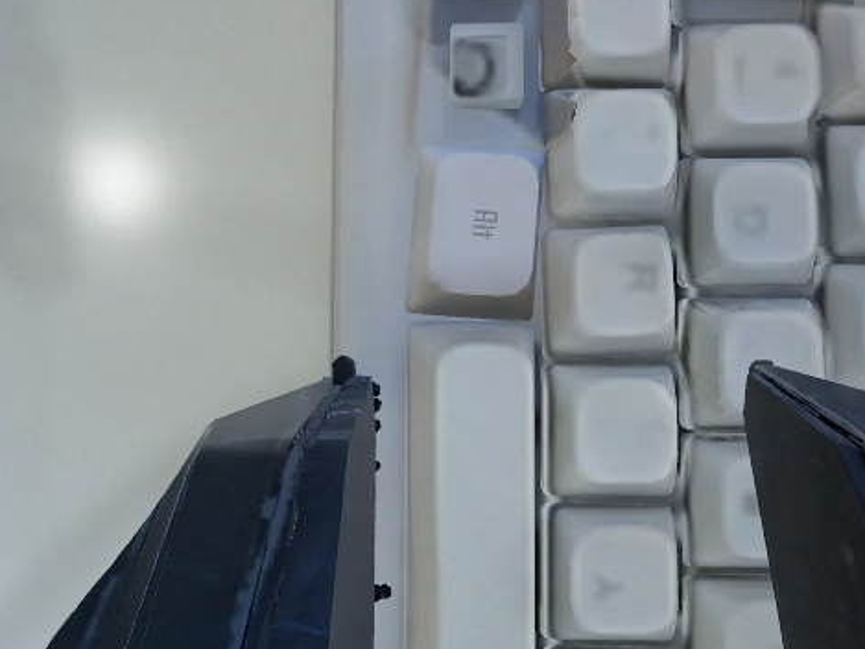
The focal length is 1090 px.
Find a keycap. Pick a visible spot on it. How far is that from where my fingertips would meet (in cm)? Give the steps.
Where the fingertips would meet: pixel (548, 388), depth ≈ 10.5 cm
Keycap: pixel (493, 277), depth ≈ 14.3 cm
Ahead = object depth − fingertip depth = 14.3 − 10.5 = 3.8 cm
Right of the fingertips ≈ -0.3 cm
Down from the fingertips ≈ -1.2 cm
Straight-line distance = √(ahead² + right² + down²) = √(3.8² + (-0.3)² + (-1.2)²) = 4.0 cm
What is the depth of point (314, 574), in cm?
6.4
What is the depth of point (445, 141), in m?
0.157
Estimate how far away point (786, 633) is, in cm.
8.9
